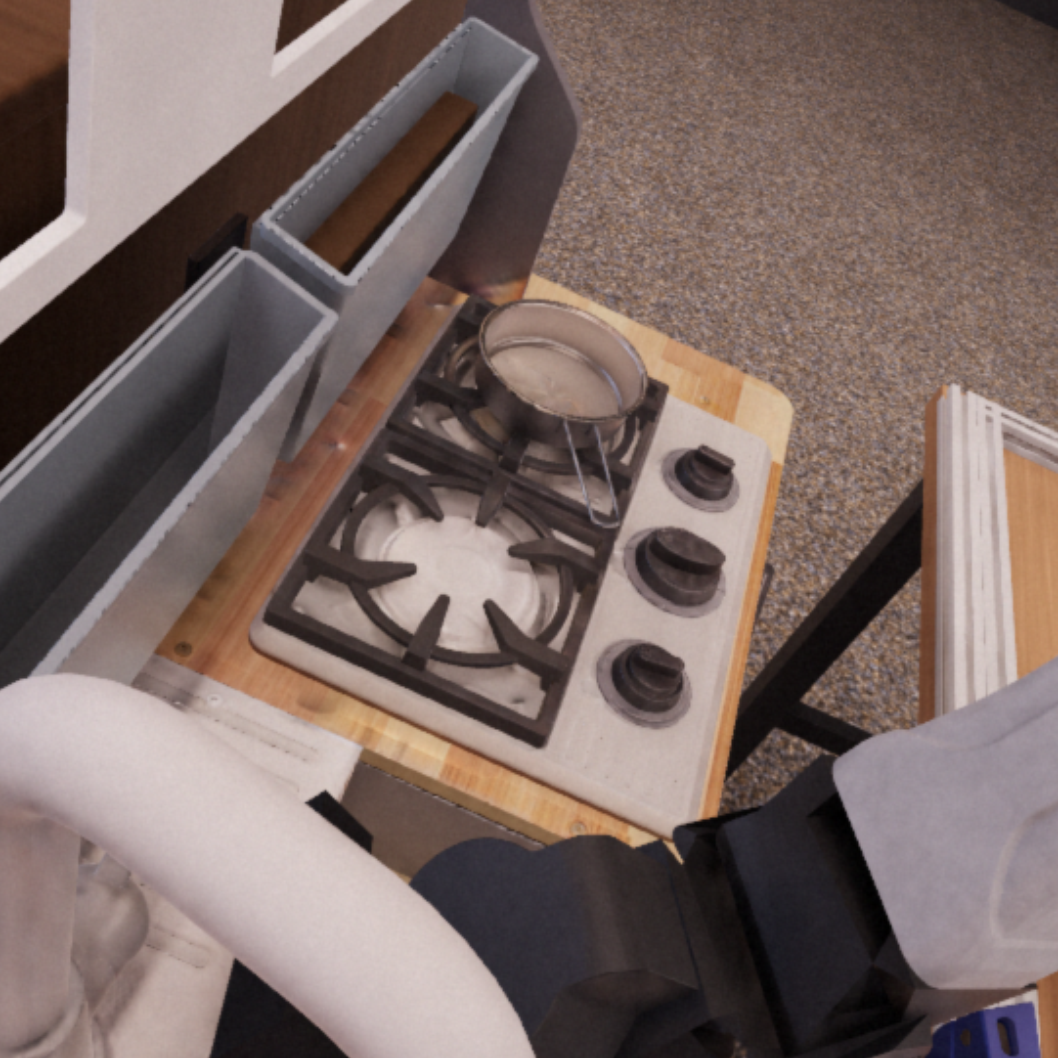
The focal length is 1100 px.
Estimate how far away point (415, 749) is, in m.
0.480
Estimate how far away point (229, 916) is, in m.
0.176
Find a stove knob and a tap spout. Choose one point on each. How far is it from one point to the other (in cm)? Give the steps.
Stove knob: at (681, 552), depth ≈ 56.9 cm
Tap spout: at (214, 832), depth ≈ 17.8 cm
Gap across the image ≈ 12.2 cm
Depth gap = 56.9 - 17.8 = 39.1 cm
Total distance = √(gap across the image² + depth gap²) = √(12.2² + 39.1²) = 41.0 cm
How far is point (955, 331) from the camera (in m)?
2.033
